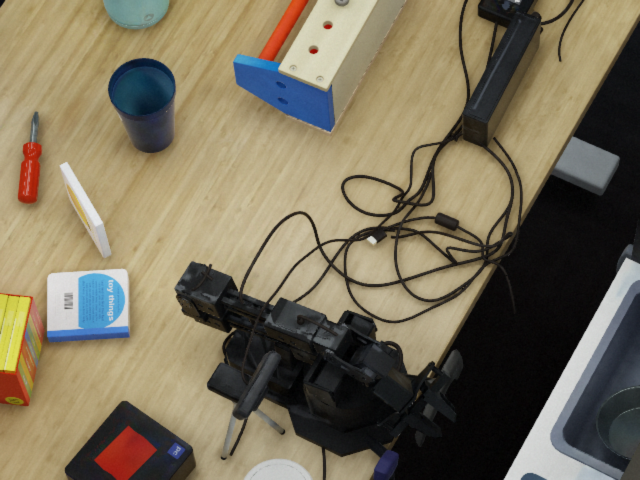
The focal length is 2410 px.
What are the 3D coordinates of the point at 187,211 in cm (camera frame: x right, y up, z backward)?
(-17.0, 3.6, -308.8)

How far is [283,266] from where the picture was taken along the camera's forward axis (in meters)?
3.046

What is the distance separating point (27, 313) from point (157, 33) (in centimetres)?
48.3

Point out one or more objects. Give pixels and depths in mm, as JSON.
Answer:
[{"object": "long black box", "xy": [520, 57], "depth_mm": 3092}, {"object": "webcam", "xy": [243, 399], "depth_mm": 2788}, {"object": "black cable", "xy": [369, 214], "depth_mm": 3069}, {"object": "dark blue cup", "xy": [135, 83], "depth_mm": 3092}]

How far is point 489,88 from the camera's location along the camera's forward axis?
307.2 centimetres

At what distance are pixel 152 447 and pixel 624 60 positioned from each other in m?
1.503

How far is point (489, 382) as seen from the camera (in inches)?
150.78

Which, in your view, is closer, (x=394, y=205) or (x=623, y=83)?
(x=394, y=205)

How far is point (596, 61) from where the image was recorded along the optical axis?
10.369 feet

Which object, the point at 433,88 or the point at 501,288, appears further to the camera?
the point at 501,288

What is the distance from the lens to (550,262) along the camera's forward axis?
3921 millimetres

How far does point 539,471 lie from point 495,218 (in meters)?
0.373

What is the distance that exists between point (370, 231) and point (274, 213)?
0.126 metres

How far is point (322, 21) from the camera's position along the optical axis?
3.064 metres

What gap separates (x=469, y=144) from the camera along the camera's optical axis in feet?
10.213

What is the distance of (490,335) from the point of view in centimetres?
386.7

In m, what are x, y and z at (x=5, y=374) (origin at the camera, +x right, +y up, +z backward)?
(-0.377, -0.161, -2.892)
